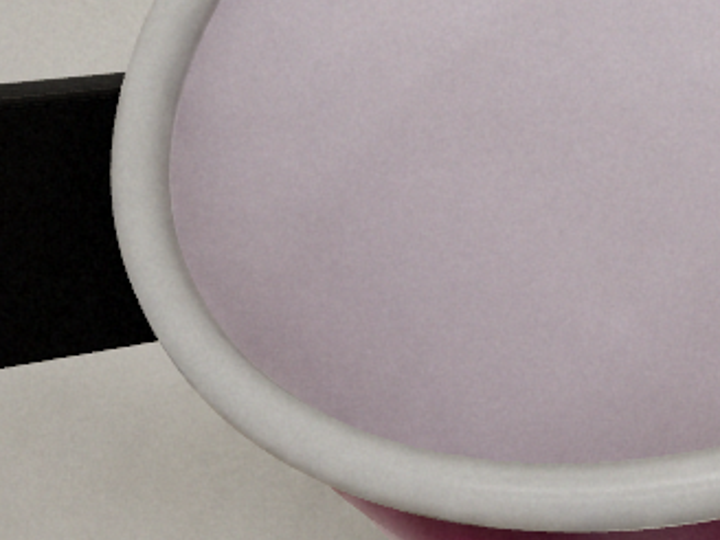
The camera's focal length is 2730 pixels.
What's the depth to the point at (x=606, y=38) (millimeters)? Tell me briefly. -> From where the picture was taken, the point at (x=606, y=38) is about 241 mm away.
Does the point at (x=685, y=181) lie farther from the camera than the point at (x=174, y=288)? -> yep
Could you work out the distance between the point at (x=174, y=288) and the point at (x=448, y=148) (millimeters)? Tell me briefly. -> From the point at (x=174, y=288) to the point at (x=448, y=148) it is 53 mm.
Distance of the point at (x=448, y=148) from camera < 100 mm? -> nope
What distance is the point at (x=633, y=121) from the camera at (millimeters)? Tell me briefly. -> Seen from the camera, the point at (x=633, y=121) lies at a depth of 247 mm.
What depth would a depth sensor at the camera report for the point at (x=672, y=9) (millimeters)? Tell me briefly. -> The point at (x=672, y=9) is at a depth of 241 mm.
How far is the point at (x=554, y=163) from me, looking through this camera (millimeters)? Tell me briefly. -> Along the camera's viewing axis, the point at (x=554, y=163) is 245 mm out.
